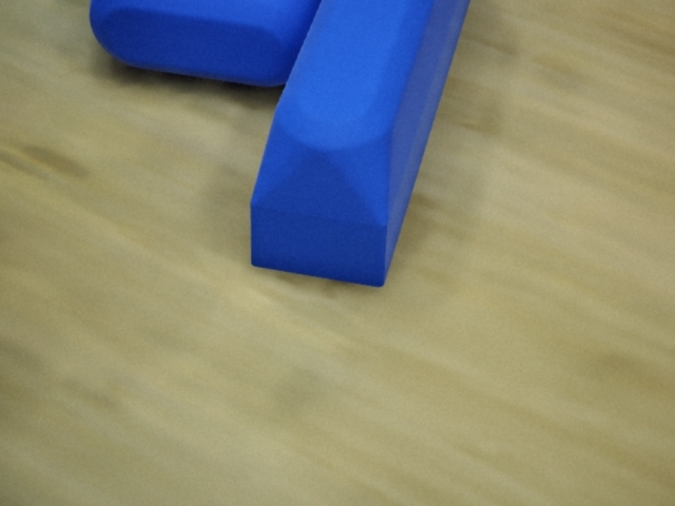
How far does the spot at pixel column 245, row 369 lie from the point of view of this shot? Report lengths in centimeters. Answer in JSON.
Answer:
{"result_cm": 36.7}
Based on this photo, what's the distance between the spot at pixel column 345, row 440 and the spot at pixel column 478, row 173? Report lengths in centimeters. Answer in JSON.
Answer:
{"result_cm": 9.6}
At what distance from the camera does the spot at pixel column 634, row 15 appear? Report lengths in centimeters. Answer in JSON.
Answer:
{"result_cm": 47.7}
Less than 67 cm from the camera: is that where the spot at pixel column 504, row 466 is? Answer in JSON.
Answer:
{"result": true}
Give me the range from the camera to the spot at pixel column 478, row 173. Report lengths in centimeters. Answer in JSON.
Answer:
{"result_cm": 42.1}
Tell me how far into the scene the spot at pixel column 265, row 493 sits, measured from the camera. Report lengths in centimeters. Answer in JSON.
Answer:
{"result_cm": 34.1}
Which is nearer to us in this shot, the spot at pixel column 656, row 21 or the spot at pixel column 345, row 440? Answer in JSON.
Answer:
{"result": "spot at pixel column 345, row 440"}
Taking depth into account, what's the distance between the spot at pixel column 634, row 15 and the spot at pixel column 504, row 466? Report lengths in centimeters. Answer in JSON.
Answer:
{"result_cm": 17.7}
